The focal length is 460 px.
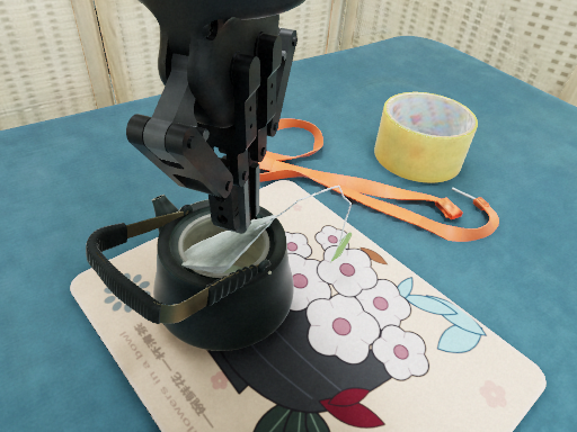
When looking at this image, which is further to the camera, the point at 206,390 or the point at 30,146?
the point at 30,146

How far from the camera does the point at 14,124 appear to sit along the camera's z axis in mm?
778

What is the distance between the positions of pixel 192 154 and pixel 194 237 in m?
0.14

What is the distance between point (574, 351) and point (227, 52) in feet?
0.99

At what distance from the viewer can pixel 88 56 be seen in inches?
30.52

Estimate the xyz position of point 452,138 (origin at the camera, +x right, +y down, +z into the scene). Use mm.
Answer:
(148, -70, 417)

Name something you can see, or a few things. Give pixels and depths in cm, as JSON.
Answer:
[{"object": "yellow tape roll", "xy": [411, 120], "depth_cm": 50.0}, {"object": "orange lanyard", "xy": [352, 186], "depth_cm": 43.4}, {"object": "tea bag tag", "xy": [342, 244], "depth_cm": 33.8}, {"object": "black kettle", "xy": [254, 308], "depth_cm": 27.7}]

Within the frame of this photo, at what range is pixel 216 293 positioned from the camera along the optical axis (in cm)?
24.5

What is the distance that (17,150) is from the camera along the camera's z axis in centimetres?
44.6

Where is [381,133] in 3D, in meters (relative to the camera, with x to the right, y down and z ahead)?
(0.092, -0.082, 0.457)

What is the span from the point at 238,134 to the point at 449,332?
0.678 ft

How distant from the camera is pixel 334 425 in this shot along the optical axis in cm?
26.5

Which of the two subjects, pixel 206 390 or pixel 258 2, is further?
pixel 206 390

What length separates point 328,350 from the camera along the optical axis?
30.1cm

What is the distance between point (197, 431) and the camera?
0.26 m

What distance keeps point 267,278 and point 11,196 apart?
262 mm

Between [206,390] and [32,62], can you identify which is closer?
[206,390]

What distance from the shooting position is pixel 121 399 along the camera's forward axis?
271 mm
